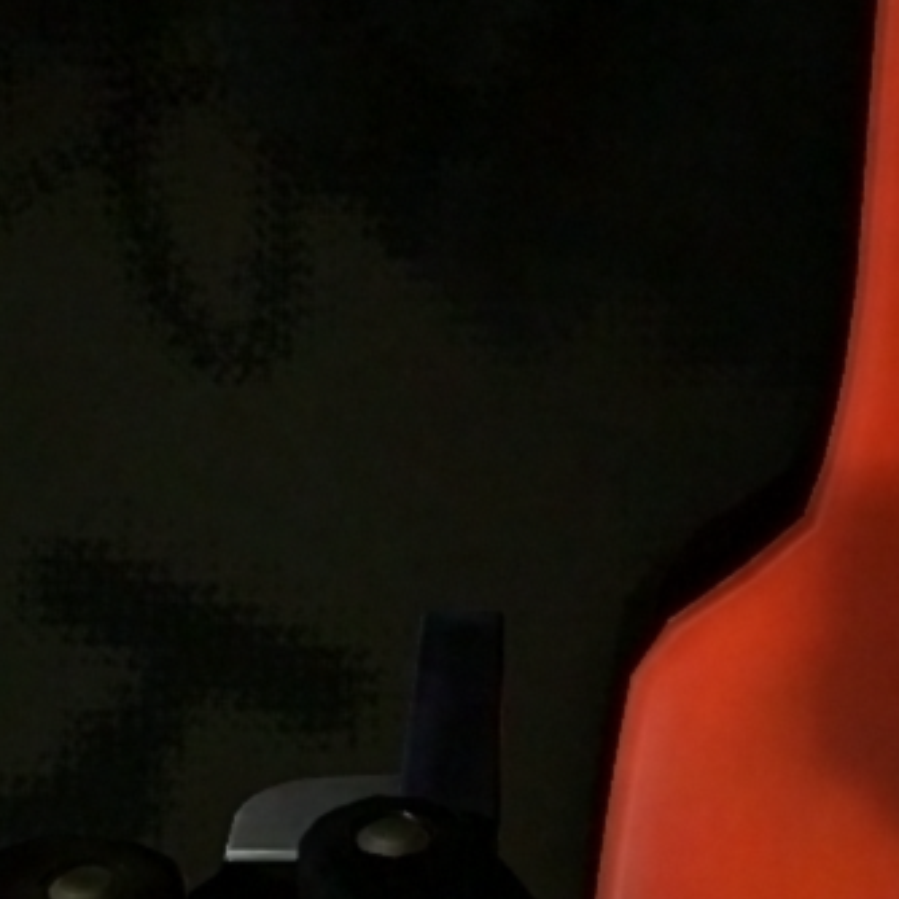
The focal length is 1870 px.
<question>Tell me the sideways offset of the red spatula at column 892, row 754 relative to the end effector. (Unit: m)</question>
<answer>right: 0.023</answer>
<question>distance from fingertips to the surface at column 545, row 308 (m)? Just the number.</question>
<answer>0.093</answer>
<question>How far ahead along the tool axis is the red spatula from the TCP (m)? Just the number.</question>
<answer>0.075</answer>
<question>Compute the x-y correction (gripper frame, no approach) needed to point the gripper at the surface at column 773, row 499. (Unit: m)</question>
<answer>right: 0.007 / down: 0.013</answer>
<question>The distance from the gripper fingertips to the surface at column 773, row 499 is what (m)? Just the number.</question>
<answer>0.090</answer>
